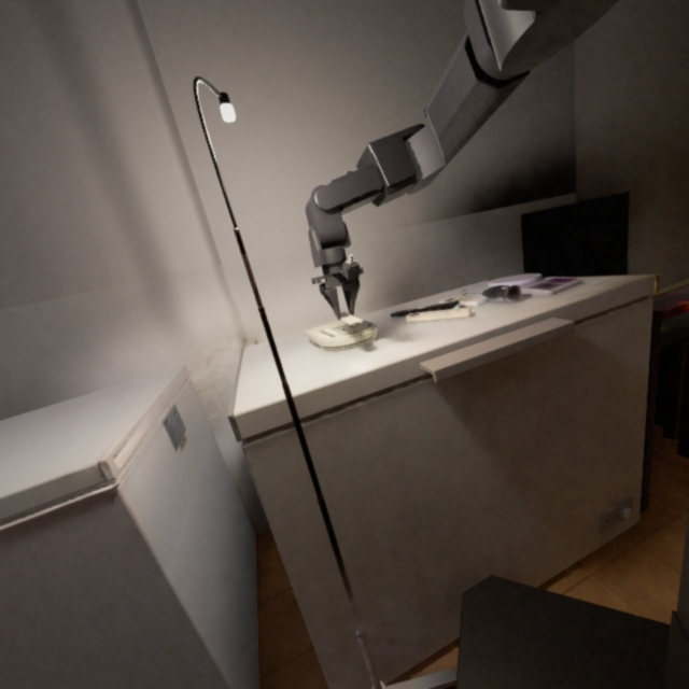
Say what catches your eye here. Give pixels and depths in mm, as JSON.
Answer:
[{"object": "lilac kitchen scale", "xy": [542, 287], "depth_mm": 767}, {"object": "cream remote", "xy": [446, 315], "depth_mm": 737}, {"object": "cream kitchen scale", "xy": [342, 337], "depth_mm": 662}]

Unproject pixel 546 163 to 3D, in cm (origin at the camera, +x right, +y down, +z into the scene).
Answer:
(102.1, -91.7, 142.5)

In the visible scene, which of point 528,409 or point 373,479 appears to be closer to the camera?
point 373,479

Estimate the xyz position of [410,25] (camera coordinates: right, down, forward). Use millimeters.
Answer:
(262, -1262, 1114)

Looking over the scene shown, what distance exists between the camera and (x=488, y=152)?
1316mm

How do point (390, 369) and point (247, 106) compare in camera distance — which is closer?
point (390, 369)

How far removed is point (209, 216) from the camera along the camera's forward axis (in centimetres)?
101.9

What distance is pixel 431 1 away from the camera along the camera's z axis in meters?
1.12

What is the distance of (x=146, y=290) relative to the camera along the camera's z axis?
1.00m

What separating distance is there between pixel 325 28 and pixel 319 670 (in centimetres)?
206.3

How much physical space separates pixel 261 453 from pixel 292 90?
1.24m

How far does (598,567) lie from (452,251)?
1.26 metres

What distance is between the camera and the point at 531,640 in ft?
1.85

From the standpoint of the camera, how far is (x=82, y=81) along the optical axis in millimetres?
833

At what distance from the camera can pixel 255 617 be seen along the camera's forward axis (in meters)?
0.88

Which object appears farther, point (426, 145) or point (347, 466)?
point (426, 145)

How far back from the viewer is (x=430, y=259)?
1328mm

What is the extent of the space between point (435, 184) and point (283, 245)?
74.4 cm
